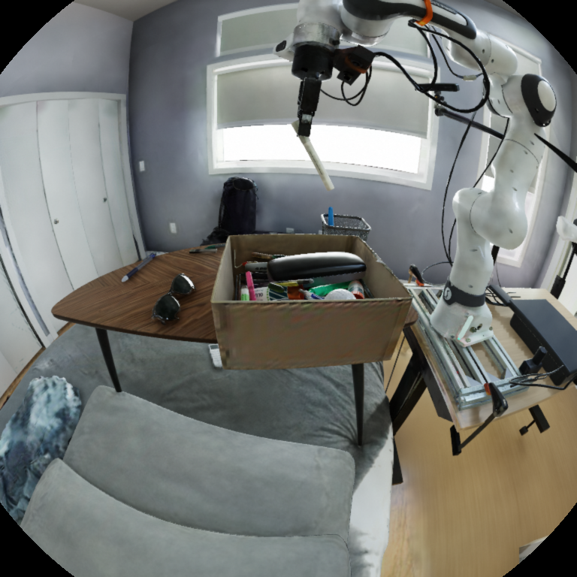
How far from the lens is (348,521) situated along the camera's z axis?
36.1cm

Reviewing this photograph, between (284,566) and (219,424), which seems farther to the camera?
(219,424)

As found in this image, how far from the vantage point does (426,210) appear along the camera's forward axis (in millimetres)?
1894

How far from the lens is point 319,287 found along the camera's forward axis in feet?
1.202

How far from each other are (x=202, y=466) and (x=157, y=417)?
195mm

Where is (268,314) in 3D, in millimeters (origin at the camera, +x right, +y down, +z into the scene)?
(-21, 27, 254)

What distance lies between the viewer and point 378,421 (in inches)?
28.46

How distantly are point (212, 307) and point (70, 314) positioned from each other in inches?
14.71

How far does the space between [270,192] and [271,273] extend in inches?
78.83

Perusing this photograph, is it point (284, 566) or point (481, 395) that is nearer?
point (284, 566)

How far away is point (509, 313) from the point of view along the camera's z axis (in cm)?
70.8

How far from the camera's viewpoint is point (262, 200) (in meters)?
2.214

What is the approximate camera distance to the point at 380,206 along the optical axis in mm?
1990

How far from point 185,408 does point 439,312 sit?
2.738 feet

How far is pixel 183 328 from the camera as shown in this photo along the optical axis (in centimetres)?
36.0

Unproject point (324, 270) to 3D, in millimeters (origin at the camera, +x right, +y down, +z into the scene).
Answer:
(53, -26, 363)

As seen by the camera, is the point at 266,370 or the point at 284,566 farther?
the point at 266,370
